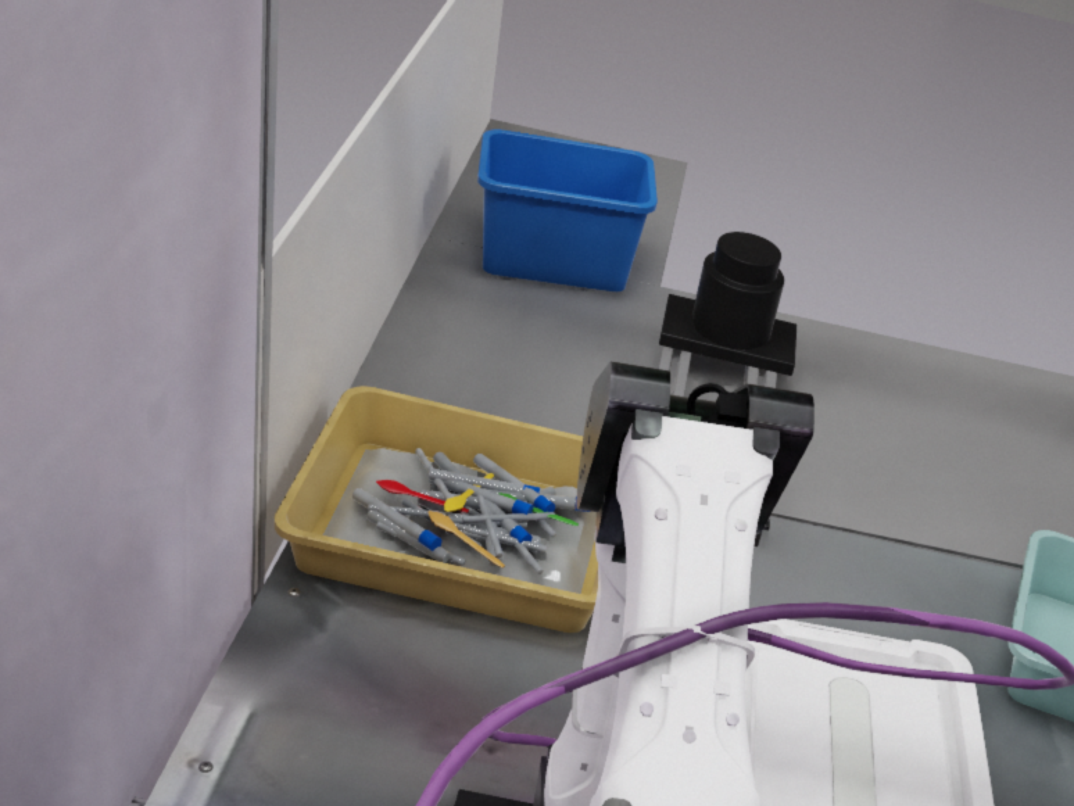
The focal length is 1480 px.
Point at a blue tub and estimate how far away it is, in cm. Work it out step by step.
Pixel: (568, 219)
Edge pixels: (482, 200), (644, 223)
Size in the image = sqrt((644 - 482)^2 + (223 - 200)^2) = 164 px
True size: about 17.1 cm
Depth = focal length * true size / size in the image = 1480 * 17.1 / 164 = 154.3 cm
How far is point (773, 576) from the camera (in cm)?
129.7
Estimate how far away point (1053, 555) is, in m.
1.33
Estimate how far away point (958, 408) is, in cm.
158.8
